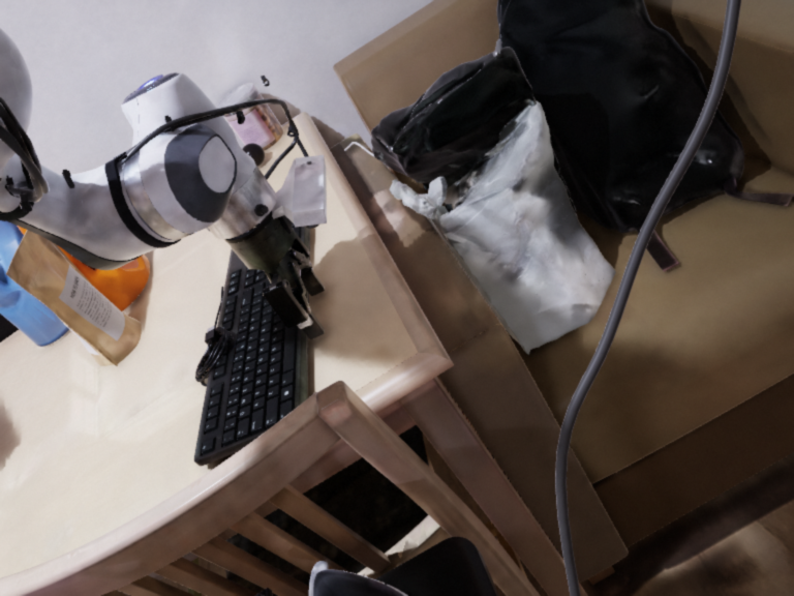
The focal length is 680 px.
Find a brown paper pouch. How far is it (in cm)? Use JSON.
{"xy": [95, 319], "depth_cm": 103.5}
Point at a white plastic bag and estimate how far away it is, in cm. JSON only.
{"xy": [543, 233], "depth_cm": 104.7}
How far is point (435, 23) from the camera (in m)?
1.259
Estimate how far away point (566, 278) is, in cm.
104.9
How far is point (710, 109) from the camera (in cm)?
24.3
